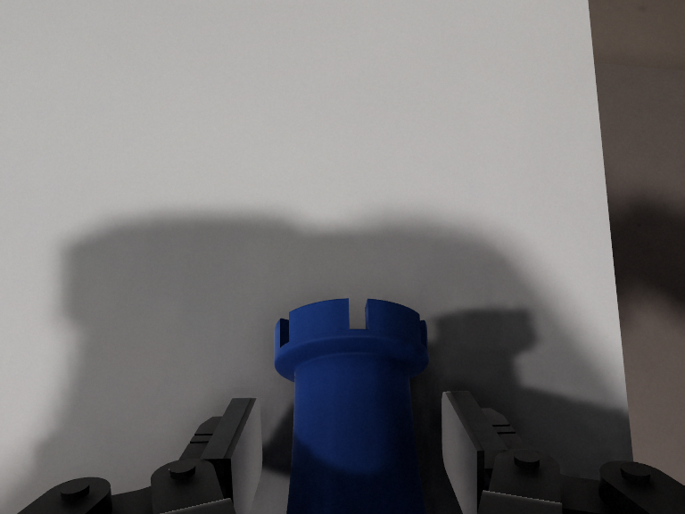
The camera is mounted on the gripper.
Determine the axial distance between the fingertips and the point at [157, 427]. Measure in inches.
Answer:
0.5 in.
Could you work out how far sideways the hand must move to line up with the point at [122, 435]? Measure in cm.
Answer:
Left: 6.7 cm.
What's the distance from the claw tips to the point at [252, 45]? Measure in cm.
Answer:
15.8 cm.
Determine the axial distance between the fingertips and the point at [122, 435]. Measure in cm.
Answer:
1.2 cm.
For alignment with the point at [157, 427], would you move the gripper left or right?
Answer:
Left.
